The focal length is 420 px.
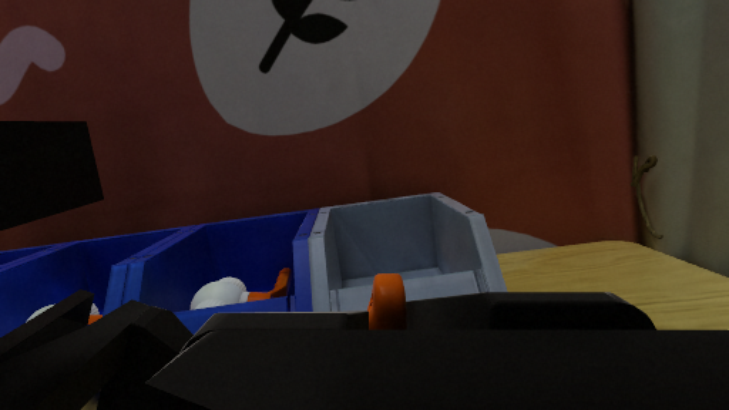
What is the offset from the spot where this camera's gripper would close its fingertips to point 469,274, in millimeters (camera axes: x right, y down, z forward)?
(61, 8, 147)

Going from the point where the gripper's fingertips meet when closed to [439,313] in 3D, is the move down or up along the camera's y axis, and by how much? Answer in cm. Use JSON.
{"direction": "up", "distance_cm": 1.8}

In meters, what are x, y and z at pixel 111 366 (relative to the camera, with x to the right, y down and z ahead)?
(-0.092, 0.059, 0.154)

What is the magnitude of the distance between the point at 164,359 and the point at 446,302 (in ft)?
0.440

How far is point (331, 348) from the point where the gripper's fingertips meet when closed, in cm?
8.3

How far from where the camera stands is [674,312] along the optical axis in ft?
0.920

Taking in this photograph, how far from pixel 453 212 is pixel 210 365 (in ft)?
0.992

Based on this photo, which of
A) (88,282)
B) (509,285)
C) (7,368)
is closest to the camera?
(7,368)

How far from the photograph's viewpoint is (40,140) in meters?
0.108

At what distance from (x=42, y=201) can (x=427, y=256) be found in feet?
1.163

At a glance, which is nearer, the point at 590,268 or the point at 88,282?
the point at 590,268

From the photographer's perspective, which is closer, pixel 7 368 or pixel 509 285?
pixel 7 368

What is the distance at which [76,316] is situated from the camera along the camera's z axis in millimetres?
161

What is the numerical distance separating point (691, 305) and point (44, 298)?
0.495 m

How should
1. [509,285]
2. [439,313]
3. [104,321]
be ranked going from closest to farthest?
[439,313]
[104,321]
[509,285]

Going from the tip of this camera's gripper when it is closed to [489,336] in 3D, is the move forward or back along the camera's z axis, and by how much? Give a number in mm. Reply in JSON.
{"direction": "back", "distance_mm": 78}

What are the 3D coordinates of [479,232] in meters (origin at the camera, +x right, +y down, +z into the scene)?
(0.077, 0.019, 0.285)

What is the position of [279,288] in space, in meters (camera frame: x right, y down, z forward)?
(-0.072, 0.071, 0.360)

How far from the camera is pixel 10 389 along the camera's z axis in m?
0.115

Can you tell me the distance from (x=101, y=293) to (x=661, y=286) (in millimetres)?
494

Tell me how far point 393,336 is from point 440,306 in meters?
0.028

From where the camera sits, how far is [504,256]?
0.442 m

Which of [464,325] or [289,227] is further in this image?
[289,227]

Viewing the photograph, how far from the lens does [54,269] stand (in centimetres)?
37.2

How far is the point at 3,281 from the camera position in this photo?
1.040ft

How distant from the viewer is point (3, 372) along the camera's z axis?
12.0 cm

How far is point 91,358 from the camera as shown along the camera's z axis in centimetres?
13.6
